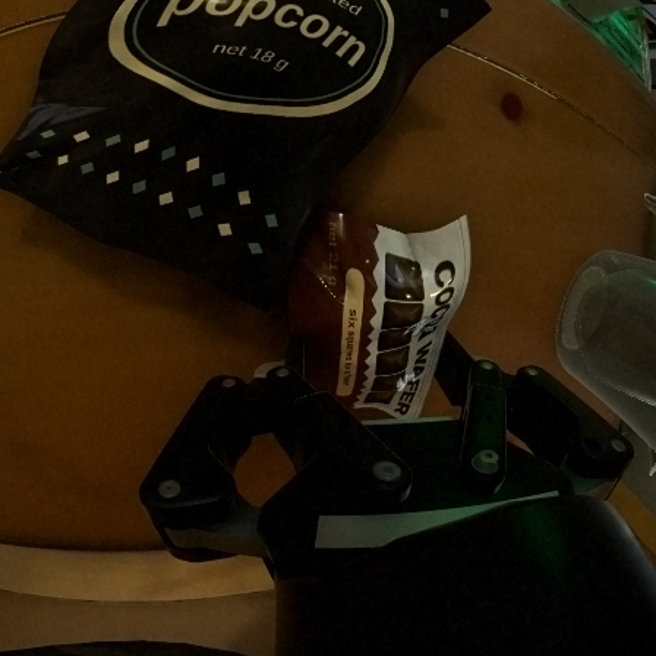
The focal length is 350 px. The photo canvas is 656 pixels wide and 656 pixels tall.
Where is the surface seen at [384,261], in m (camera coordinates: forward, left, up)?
(0.136, -0.022, 0.026)

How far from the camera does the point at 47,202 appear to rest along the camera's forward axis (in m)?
0.086

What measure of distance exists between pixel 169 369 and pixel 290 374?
0.068 metres

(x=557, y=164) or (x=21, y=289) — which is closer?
(x=21, y=289)

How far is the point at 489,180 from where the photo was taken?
0.165m

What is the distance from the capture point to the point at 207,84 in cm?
7.8

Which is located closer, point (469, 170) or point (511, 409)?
point (511, 409)

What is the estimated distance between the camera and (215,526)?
0.069 meters

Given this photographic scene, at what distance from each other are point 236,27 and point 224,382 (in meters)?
0.112

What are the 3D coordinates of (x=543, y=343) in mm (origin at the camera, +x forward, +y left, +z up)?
(234, -166, -11)

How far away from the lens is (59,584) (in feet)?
0.453

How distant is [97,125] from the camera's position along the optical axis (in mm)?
78

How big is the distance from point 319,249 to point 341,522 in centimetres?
10.4

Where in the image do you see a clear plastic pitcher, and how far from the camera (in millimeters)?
(636,306), 155 millimeters

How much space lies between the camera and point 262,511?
7.0cm

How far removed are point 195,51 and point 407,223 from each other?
118 millimetres

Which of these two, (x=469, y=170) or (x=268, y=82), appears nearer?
(x=268, y=82)

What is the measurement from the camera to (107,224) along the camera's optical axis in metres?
0.095

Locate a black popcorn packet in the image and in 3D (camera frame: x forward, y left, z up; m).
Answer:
[207,166], at (0.093, 0.036, 0.049)
